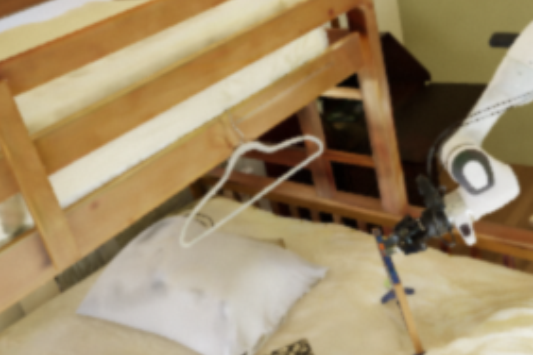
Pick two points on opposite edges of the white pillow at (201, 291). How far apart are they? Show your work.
Physical size ~ 37.5 cm
Endpoints: (183, 343), (224, 230)
Size in the image = sqrt((224 - 183)**2 + (343 - 230)**2) = 120 px
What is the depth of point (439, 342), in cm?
165.1
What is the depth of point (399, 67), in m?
3.367
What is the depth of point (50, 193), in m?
1.154
